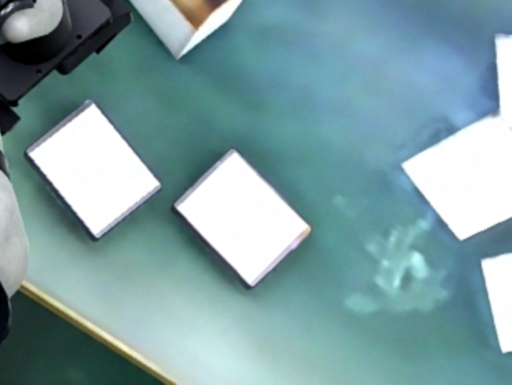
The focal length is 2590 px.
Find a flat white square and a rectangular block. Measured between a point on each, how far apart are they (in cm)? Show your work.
Flat white square: pixel (459, 181), depth ≈ 210.5 cm
Rectangular block: pixel (254, 242), depth ≈ 204.8 cm
Gap in the image plane ≈ 17.9 cm
Depth gap = 210.5 − 204.8 = 5.7 cm
Total distance = √(gap in the image plane² + depth gap²) = √(17.9² + 5.7²) = 18.8 cm
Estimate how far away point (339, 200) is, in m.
2.10
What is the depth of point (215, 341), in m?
2.07
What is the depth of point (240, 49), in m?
2.12
